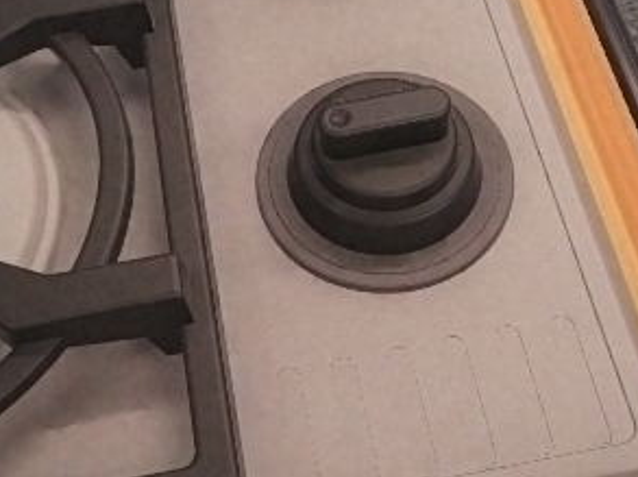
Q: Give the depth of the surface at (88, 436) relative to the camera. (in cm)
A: Approximately 18.6 cm
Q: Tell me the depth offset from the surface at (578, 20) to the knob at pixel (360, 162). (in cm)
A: Approximately -4.7 cm
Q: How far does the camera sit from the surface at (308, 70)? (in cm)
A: Approximately 22.2 cm
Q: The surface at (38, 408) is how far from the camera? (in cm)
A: Approximately 18.9 cm
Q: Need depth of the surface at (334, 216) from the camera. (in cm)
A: Approximately 19.4 cm
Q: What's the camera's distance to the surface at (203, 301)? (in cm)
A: Approximately 18.6 cm
